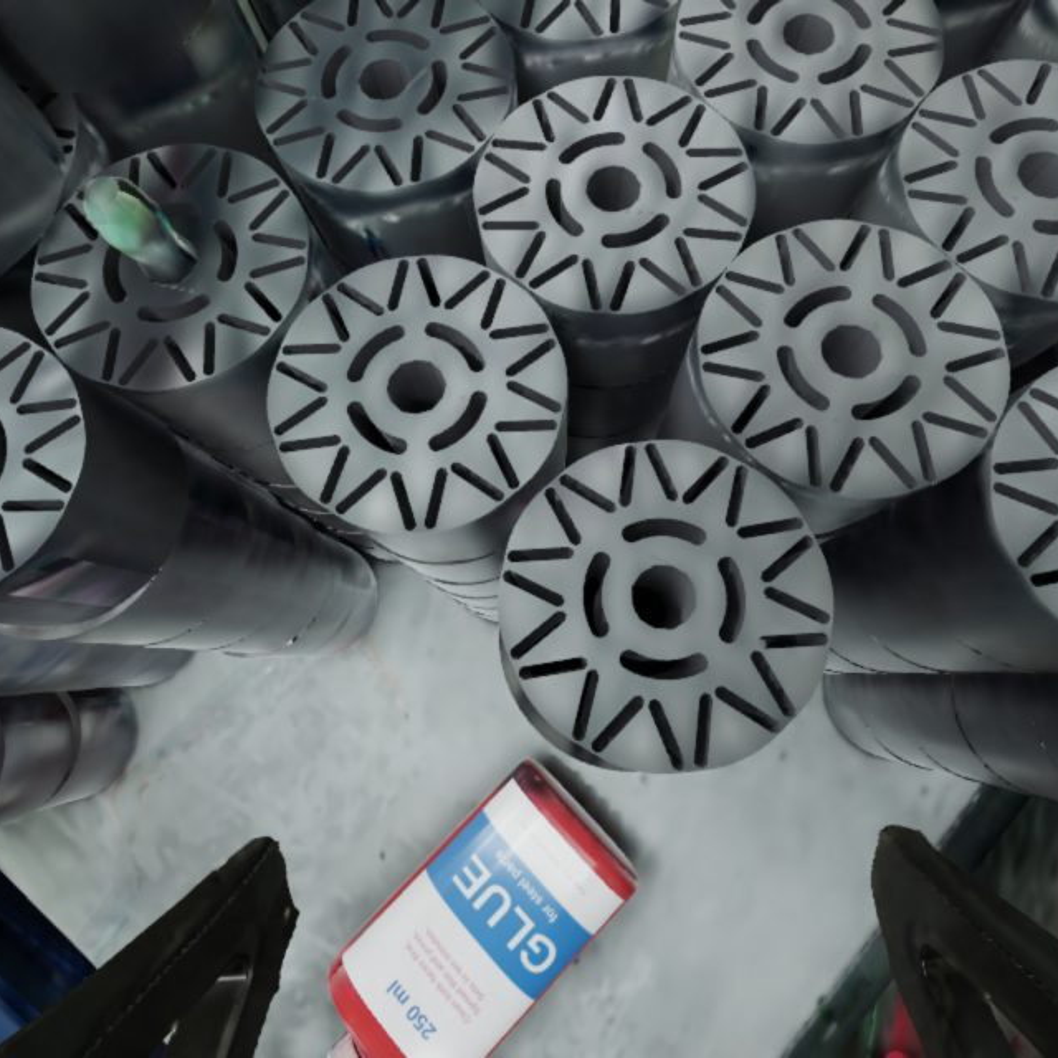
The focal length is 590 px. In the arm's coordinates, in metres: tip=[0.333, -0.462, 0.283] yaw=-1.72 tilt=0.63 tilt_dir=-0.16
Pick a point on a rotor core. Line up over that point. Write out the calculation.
Rotor core: at (751, 572)
Spot straight below the gripper: (568, 718)
Error right in the picture ~ 0.041 m
Error up in the picture ~ 0.049 m
Picture right, in the arm's axes = (cos(yaw), sin(yaw)) = (cos(-1.72), sin(-1.72)) = (-0.149, -0.989)
Picture up, in the arm's axes = (-sin(yaw), cos(yaw)) = (0.989, -0.149)
Move = error right * picture right + error up * picture up = 0.041 * (-0.149, -0.989) + 0.049 * (0.989, -0.149) = (0.042, -0.048) m
New position = tip + move = (0.333, -0.462) + (0.042, -0.048) = (0.375, -0.510) m
Length of the move = sqrt(0.042**2 + (-0.048)**2) = 0.064 m
Lined up already (within 0.02 m)? 0.064 >= 0.02, so no
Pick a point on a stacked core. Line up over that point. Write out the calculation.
Stacked core: at (212, 539)
Spot straight below the gripper: (568, 718)
Error right in the picture ~ -0.118 m
Error up in the picture ~ 0.074 m
Picture right, in the arm's axes = (cos(yaw), sin(yaw)) = (cos(-1.72), sin(-1.72)) = (-0.149, -0.989)
Picture up, in the arm's axes = (-sin(yaw), cos(yaw)) = (0.989, -0.149)
Move = error right * picture right + error up * picture up = -0.118 * (-0.149, -0.989) + 0.074 * (0.989, -0.149) = (0.091, 0.106) m
New position = tip + move = (0.333, -0.462) + (0.091, 0.106) = (0.424, -0.356) m
Length of the move = sqrt(0.091**2 + 0.106**2) = 0.140 m
Lined up already (within 0.02 m)? 0.140 >= 0.02, so no
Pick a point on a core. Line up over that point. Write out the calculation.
Core: at (1040, 184)
Spot straight below the gripper: (568, 718)
Error right in the picture ~ 0.134 m
Error up in the picture ~ 0.155 m
Picture right, in the arm's axes = (cos(yaw), sin(yaw)) = (cos(-1.72), sin(-1.72)) = (-0.149, -0.989)
Picture up, in the arm's axes = (-sin(yaw), cos(yaw)) = (0.989, -0.149)
Move = error right * picture right + error up * picture up = 0.134 * (-0.149, -0.989) + 0.155 * (0.989, -0.149) = (0.133, -0.156) m
New position = tip + move = (0.333, -0.462) + (0.133, -0.156) = (0.466, -0.618) m
Length of the move = sqrt(0.133**2 + (-0.156)**2) = 0.205 m
Lined up already (within 0.02 m)? 0.205 >= 0.02, so no
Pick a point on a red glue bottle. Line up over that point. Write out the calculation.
Red glue bottle: at (440, 944)
Spot straight below the gripper: (568, 718)
Error right in the picture ~ -0.069 m
Error up in the picture ~ -0.106 m
Picture right, in the arm's axes = (cos(yaw), sin(yaw)) = (cos(-1.72), sin(-1.72)) = (-0.149, -0.989)
Picture up, in the arm's axes = (-sin(yaw), cos(yaw)) = (0.989, -0.149)
Move = error right * picture right + error up * picture up = -0.069 * (-0.149, -0.989) + (-0.106) * (0.989, -0.149) = (-0.095, 0.084) m
New position = tip + move = (0.333, -0.462) + (-0.095, 0.084) = (0.238, -0.378) m
Length of the move = sqrt((-0.095)**2 + 0.084**2) = 0.127 m
Lined up already (within 0.02 m)? 0.127 >= 0.02, so no
